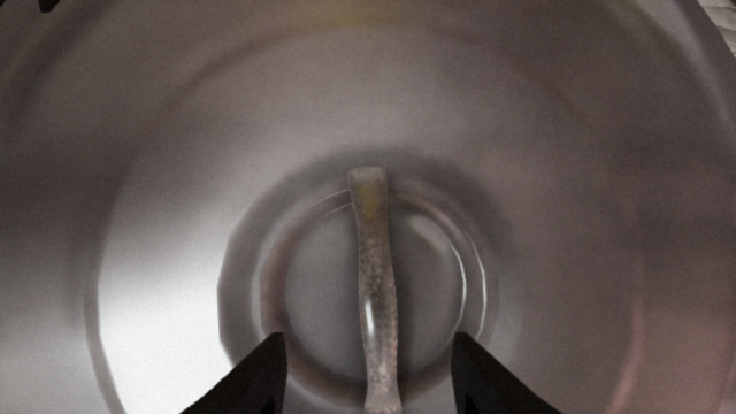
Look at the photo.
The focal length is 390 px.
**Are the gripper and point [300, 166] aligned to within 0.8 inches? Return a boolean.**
False

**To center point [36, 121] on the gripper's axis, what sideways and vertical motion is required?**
Left 14.2 centimeters; up 4.5 centimeters

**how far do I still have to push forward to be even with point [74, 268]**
Approximately 6.0 centimeters

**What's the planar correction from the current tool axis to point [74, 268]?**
Left 12.6 centimeters; down 1.3 centimeters

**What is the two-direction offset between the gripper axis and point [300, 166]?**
Left 2.9 centimeters; up 2.7 centimeters

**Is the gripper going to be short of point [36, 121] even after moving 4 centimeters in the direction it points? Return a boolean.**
True

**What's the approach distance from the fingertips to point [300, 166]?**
Approximately 7.9 centimeters

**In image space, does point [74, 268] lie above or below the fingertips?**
Above

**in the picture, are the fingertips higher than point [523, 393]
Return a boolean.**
True

